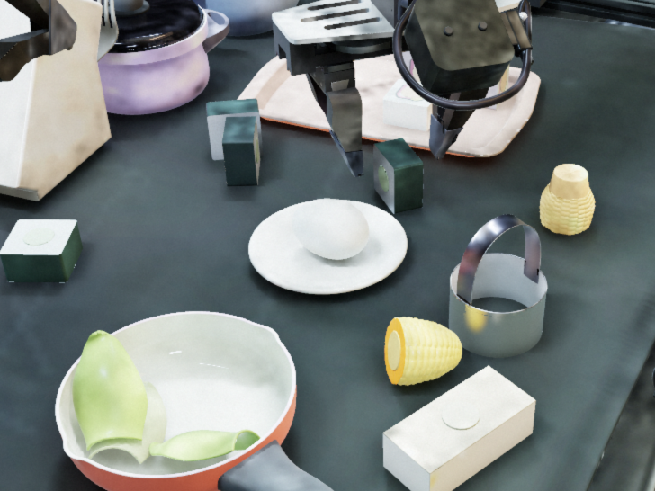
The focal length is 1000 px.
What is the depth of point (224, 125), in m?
0.715
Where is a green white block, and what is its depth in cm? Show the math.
Position in the image: (53, 254)
Edge pixels: (0, 250), (81, 250)
Size in pixels = 81 − 0 = 81 px
True size ≈ 4.9 cm
Depth = focal length × true size / size in pixels = 1000 × 4.9 / 81 = 60.5 cm
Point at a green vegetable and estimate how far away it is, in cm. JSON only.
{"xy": [220, 446], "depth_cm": 46.1}
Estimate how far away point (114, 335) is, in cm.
52.2
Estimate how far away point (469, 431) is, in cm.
48.6
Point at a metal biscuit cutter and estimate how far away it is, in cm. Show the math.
Position in the image: (496, 330)
Edge pixels: (496, 357), (500, 215)
Size in pixels = √((500 − 496)² + (357 − 215)²) = 142 px
True size ≈ 8.1 cm
Depth = focal length × true size / size in pixels = 1000 × 8.1 / 142 = 57.0 cm
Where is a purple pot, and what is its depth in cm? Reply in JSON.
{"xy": [170, 66], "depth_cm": 76.3}
